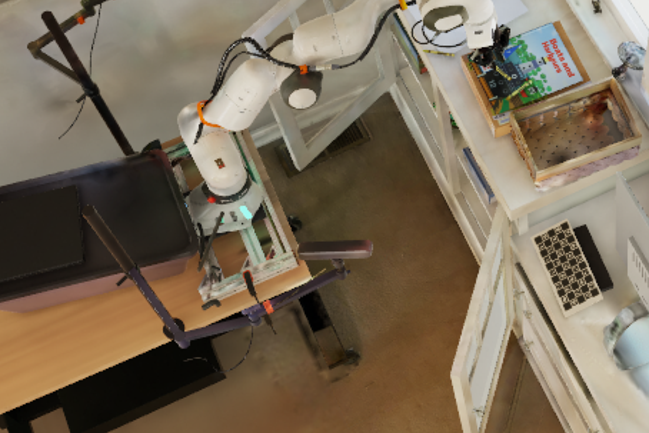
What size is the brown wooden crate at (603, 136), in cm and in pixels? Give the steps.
Real span ≈ 30.7 cm
Edge pixels: (520, 154), (631, 113)
Apparent span = √((631 − 520)² + (154 − 113)²) = 118 px
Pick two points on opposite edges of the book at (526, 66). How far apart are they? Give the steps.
Real span ≈ 25.3 cm
Edge pixels: (481, 85), (567, 50)
Apparent span = √((567 − 481)² + (85 − 50)²) = 93 px
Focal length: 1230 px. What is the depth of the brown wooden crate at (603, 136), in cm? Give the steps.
Distance from the camera = focal length × real span / apparent span = 1230 × 30.7 / 118 = 320.0 cm
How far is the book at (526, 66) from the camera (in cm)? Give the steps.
Distance from the camera = focal length × real span / apparent span = 1230 × 25.3 / 93 = 334.6 cm
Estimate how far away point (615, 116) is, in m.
3.286
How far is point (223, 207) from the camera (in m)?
3.411
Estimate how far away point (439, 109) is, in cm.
379.7
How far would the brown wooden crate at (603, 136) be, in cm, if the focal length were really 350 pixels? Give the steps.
Distance from the camera = focal length × real span / apparent span = 350 × 30.7 / 118 = 91.1 cm
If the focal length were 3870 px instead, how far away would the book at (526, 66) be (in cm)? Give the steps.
Distance from the camera = focal length × real span / apparent span = 3870 × 25.3 / 93 = 1052.8 cm
